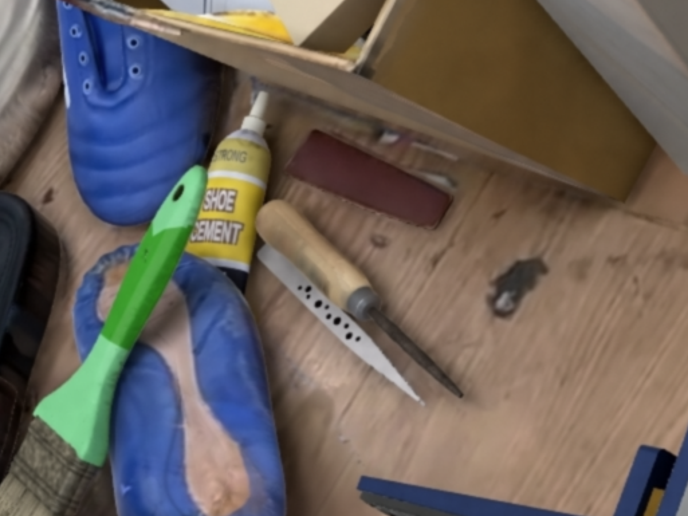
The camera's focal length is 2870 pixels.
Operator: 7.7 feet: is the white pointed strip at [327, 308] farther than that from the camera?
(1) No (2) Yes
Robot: (1) No
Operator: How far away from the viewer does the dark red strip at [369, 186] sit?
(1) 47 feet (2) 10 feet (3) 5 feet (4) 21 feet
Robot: (3) 5 feet
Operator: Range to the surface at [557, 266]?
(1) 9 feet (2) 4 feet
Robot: (2) 4 feet
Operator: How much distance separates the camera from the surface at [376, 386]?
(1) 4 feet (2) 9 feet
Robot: (1) 4 feet
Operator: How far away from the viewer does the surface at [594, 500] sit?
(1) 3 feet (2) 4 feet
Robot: (2) 4 feet
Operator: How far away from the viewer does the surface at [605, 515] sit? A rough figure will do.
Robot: 4 feet
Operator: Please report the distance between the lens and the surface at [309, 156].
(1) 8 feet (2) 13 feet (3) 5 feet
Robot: (3) 5 feet
